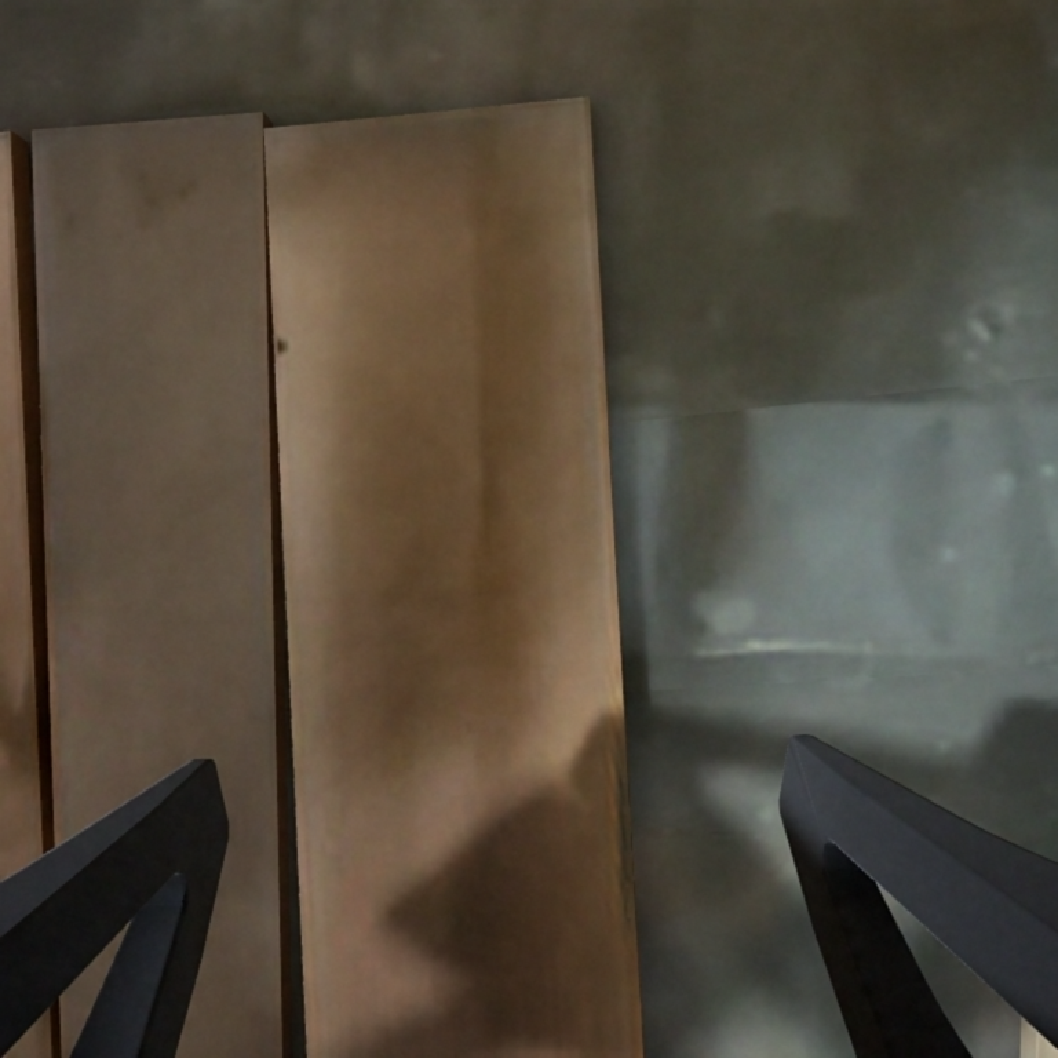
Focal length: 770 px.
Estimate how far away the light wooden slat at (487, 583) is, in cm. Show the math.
True size ≈ 6.9 cm
Endpoints: (285, 595), (616, 577)
Apparent size = √((616 − 285)² + (595 − 577)²) = 331 px
Depth = focal length × true size ÷ apparent size = 770 × 6.9 ÷ 331 = 16.1 cm
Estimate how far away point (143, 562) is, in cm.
16.4
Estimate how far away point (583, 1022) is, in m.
0.15
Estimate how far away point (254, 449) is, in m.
0.16
